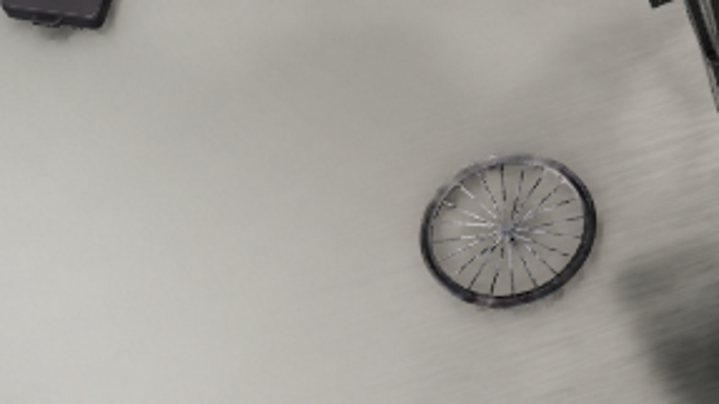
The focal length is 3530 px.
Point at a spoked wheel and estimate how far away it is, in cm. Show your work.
Pixel: (544, 161)
Edges: (418, 230), (595, 230)
Apparent size = 595 - 418 = 177 px
Actual size ~ 6.8 cm
Depth = focal length * actual size / apparent size = 3530 * 6.8 / 177 = 135.6 cm
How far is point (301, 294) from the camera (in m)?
1.353
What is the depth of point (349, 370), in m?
1.335
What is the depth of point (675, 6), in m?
1.365
